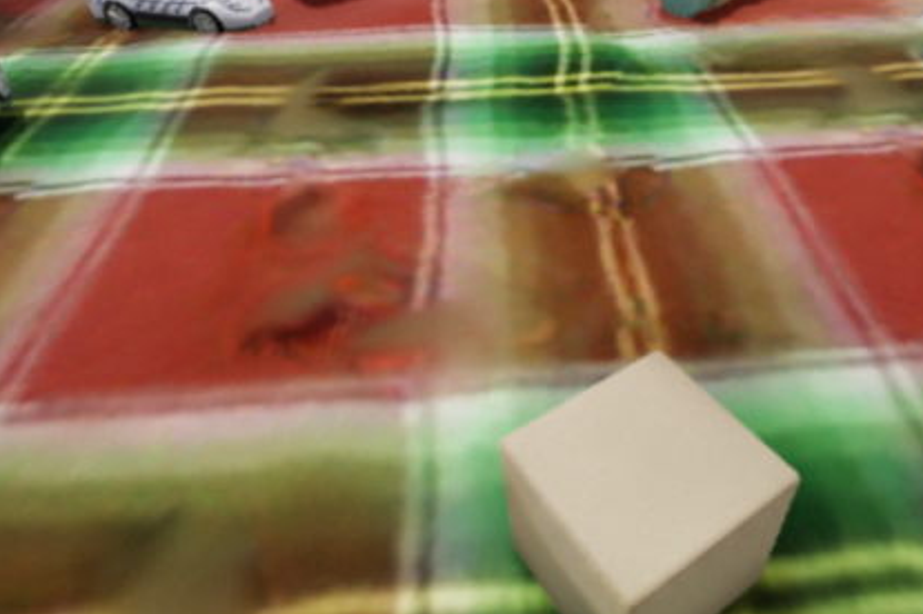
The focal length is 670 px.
Looking at the picture, what's the actual width of the beige cube?
3.4 cm.

camera to the beige cube distance pls
7.7 cm.

